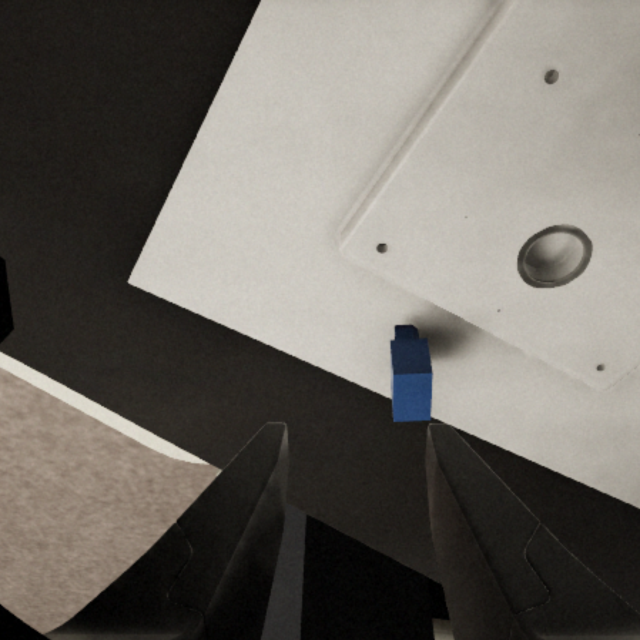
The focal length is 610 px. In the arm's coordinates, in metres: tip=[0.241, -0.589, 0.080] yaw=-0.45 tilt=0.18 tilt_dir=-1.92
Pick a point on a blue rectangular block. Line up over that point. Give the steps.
Blue rectangular block: at (408, 362)
Where the gripper would land: (352, 257)
Gap right in the image ≈ 0.017 m
Gap up in the image ≈ -0.029 m
Image right, in the arm's axes = (cos(yaw), sin(yaw)) = (cos(-0.45), sin(-0.45)) = (0.900, -0.435)
Image up, in the arm's axes = (-sin(yaw), cos(yaw)) = (0.435, 0.900)
Move = gap right × image right + gap up × image up = 0.017 × (0.900, -0.435) + (-0.029) × (0.435, 0.900) = (0.003, -0.033) m
Goal = tip + move = (0.241, -0.589) + (0.003, -0.033) = (0.244, -0.622) m
Length of the move = √(0.003² + (-0.033)²) = 0.033 m
Lined up already (within 0.02 m)? 0.033 ≥ 0.02, so no
